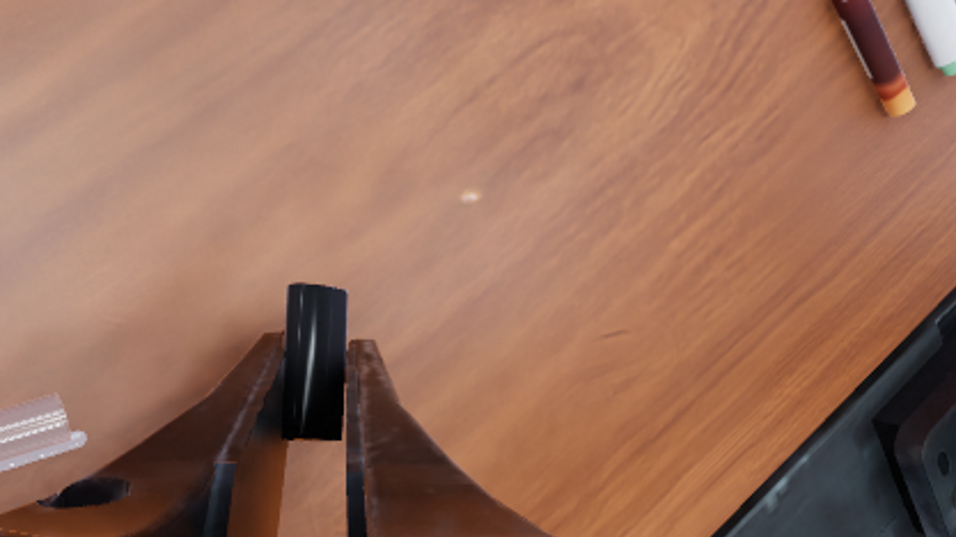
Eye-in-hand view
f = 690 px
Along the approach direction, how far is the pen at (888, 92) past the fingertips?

139 mm

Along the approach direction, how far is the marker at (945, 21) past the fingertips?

164 mm

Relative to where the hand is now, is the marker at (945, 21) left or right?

right

